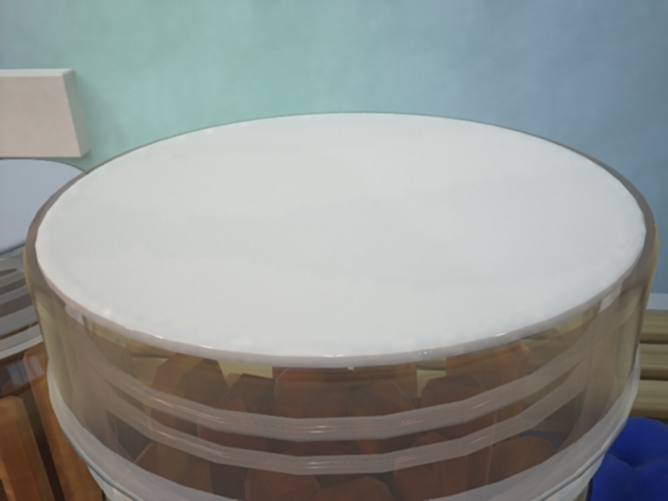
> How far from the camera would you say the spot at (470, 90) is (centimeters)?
43.0 cm
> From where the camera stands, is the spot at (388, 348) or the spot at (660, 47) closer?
the spot at (388, 348)
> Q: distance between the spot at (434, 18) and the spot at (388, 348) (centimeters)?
40.8 cm
